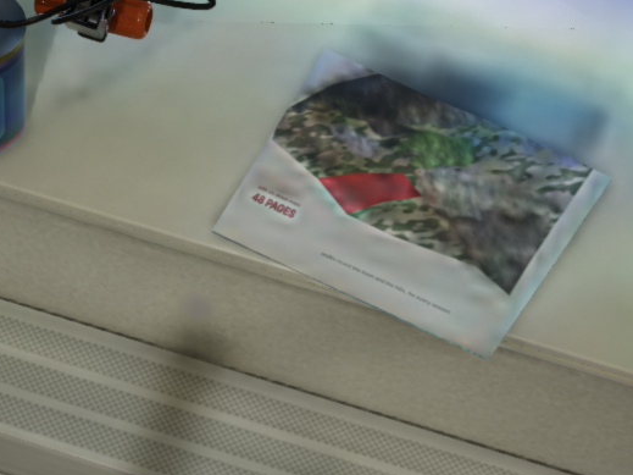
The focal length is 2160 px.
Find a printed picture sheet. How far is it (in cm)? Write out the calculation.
Location: (418, 231)
Opposite edges: (269, 138), (551, 269)
Span in the image = √((551 - 269)² + (269 - 138)²) = 311 px
Actual span ≈ 23.8 cm
Distance from the camera = focal length · actual span / span in the image = 2160 · 23.8 / 311 = 165.3 cm
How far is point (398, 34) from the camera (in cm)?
176.3
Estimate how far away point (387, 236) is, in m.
1.631
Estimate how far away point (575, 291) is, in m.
1.615
